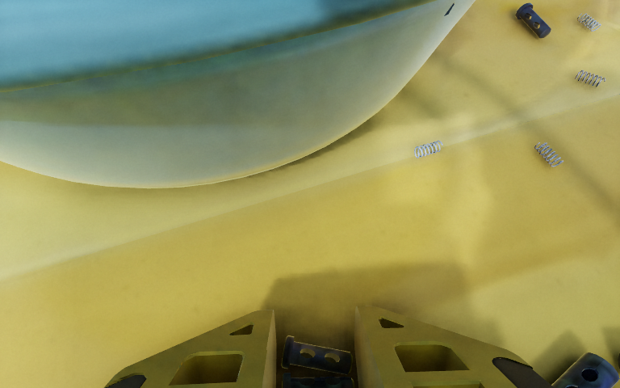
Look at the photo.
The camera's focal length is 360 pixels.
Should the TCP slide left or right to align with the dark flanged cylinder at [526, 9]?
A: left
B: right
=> B: right
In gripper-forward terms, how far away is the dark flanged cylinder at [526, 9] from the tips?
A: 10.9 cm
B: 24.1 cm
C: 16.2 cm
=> A: 10.9 cm
